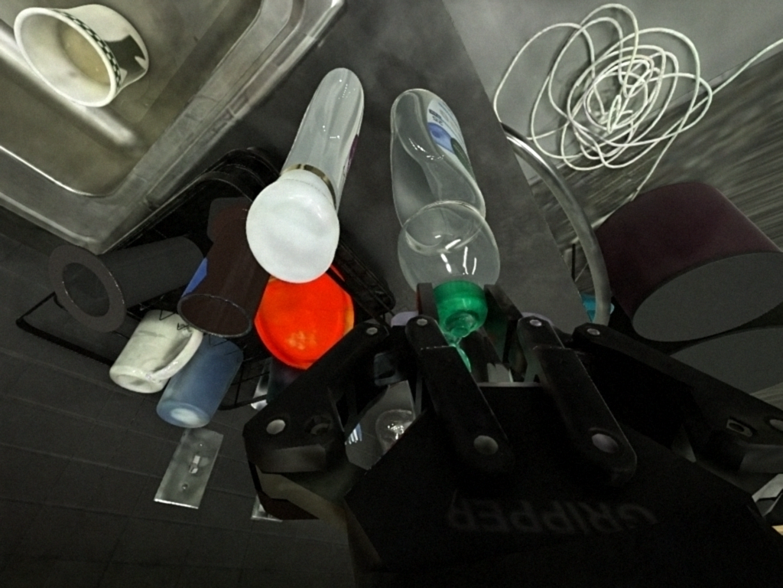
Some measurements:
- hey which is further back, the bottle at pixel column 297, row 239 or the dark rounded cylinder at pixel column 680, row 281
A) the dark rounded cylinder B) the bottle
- A) the dark rounded cylinder
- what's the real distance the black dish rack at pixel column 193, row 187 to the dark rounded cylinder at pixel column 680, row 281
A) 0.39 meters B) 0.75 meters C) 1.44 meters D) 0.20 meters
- C) 1.44 meters
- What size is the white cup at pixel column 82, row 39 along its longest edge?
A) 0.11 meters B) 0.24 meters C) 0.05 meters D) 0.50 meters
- A) 0.11 meters
